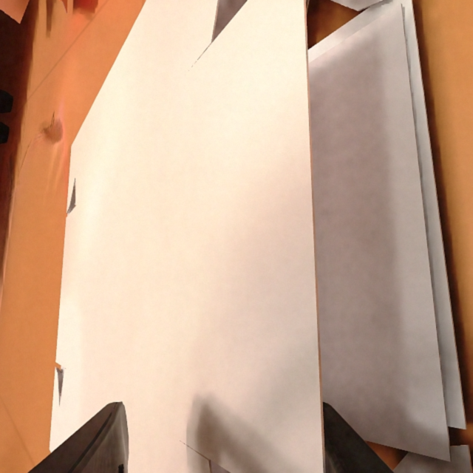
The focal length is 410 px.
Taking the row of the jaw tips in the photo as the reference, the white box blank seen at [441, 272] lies above it.
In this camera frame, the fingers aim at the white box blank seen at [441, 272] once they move up.
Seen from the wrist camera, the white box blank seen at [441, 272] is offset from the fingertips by 5.1 centimeters right.
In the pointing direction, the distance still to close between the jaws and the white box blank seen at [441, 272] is 1.5 centimeters.
